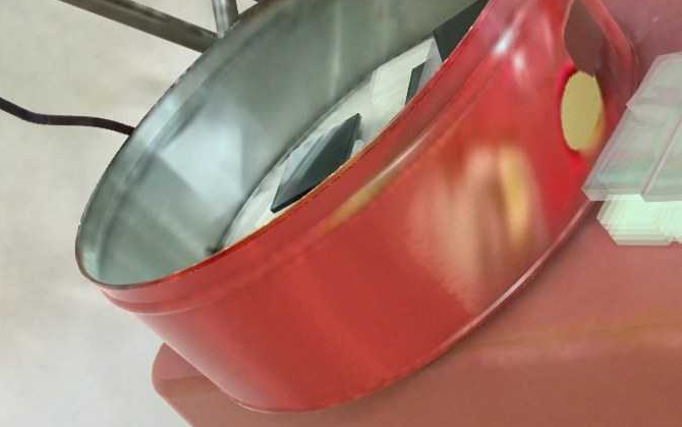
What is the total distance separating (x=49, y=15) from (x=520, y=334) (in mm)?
916

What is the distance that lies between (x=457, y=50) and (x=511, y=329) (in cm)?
10.7

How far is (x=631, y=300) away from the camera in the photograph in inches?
13.76

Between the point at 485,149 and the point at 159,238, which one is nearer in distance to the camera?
the point at 485,149

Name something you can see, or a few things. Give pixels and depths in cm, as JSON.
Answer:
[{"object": "translucent slab", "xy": [644, 119], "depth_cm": 36.3}, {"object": "dark cable", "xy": [100, 122], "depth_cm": 57.7}]

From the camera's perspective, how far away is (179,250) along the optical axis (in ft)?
1.854

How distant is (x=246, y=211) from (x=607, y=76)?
0.251 m

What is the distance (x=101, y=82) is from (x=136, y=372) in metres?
0.336

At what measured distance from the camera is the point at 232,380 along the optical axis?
441 millimetres

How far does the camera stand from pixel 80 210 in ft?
3.744

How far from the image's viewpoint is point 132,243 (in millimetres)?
538

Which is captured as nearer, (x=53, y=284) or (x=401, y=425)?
(x=401, y=425)

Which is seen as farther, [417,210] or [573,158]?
[573,158]

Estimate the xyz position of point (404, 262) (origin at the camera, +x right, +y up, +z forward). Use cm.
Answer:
(2.3, -1.8, 37.5)

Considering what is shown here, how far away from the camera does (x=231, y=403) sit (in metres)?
0.512

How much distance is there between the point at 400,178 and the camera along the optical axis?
1.179ft

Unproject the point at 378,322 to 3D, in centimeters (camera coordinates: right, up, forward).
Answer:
(1.4, -4.2, 38.8)

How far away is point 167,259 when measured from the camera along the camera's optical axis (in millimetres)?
554
